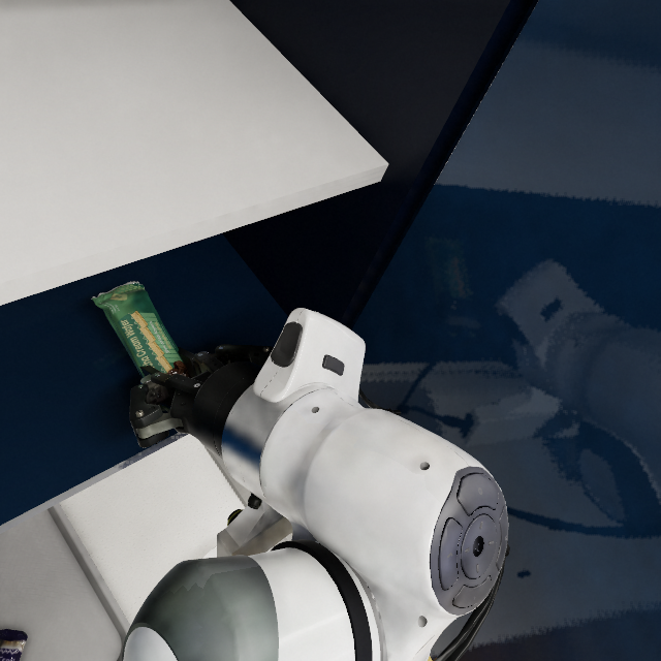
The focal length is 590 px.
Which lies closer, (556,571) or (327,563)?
(327,563)

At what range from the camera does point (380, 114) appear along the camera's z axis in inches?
18.25

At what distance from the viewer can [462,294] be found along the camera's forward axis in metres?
0.443

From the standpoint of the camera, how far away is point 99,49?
450 mm

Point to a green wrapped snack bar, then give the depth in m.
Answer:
(148, 338), 0.542 m

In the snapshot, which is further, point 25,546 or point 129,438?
point 25,546

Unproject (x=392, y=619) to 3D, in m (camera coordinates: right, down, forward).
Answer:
(0.033, 0.153, 0.314)

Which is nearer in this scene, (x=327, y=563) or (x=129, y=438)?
(x=327, y=563)

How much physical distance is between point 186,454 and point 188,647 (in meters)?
0.994

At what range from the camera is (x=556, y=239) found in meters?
0.361

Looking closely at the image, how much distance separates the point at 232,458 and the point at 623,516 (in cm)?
24.3

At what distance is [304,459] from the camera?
0.339 meters

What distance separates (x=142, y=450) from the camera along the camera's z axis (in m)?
0.542

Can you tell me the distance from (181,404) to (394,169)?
249 millimetres

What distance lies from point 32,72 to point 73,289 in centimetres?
25.3

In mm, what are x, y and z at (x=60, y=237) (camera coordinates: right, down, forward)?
(-155, -53, 340)

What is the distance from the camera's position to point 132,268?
2.151 ft

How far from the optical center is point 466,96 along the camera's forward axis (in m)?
0.411
